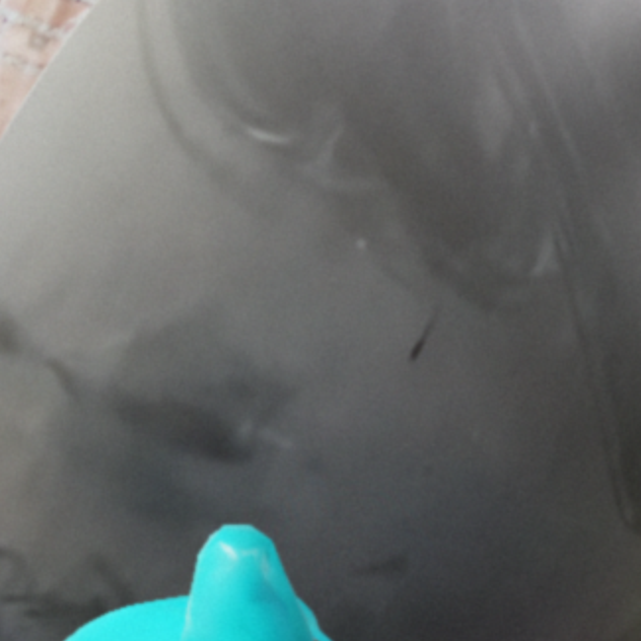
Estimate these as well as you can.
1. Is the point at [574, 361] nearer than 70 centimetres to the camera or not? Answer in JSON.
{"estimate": true}
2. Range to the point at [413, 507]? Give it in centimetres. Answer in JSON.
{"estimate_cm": 35.1}
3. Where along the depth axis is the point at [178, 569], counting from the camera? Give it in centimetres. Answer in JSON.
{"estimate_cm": 30.9}
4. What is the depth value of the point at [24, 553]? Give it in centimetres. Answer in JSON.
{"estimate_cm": 27.7}
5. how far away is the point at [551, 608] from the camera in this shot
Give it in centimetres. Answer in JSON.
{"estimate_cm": 41.4}
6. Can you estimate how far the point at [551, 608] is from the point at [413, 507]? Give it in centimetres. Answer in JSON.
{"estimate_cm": 27.9}
